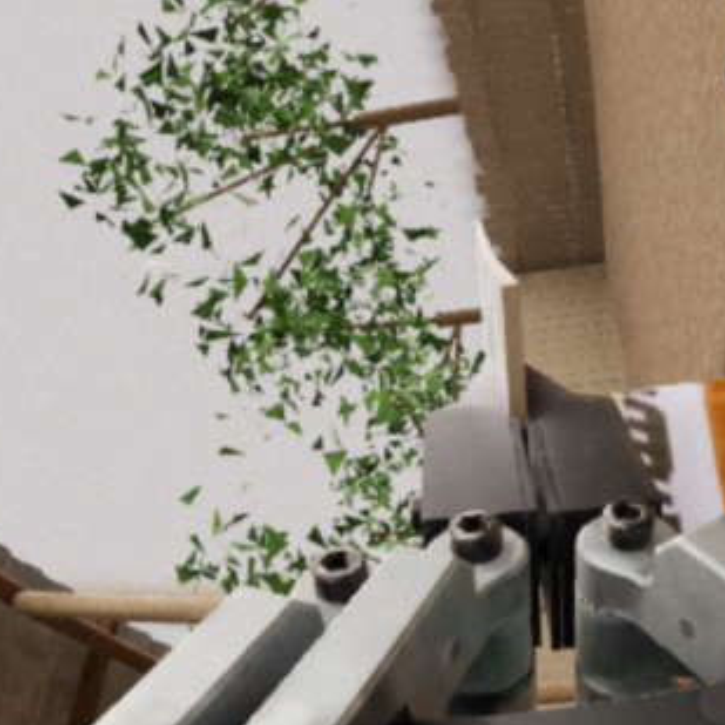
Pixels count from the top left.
Which is further into the scene, the spot at pixel (x=500, y=456) or the spot at pixel (x=381, y=658)? Answer: the spot at pixel (x=500, y=456)
depth from camera for the spot at pixel (x=585, y=519)
(Unit: metres) A rough figure will do. Answer: approximately 0.08m
The spot at pixel (x=561, y=552) is how far from the camera? (Unit: metres) A rough figure will do. Answer: approximately 0.08m
Say the depth of the spot at pixel (x=559, y=505). (Unit: metres) A rough figure will do. Answer: approximately 0.08m
More than 0.12m between the camera and the spot at pixel (x=651, y=456)? (Y/N) Answer: Y
Estimate the camera's range to the spot at pixel (x=606, y=568). (Unit: metres) A rough figure will do. Answer: approximately 0.07m
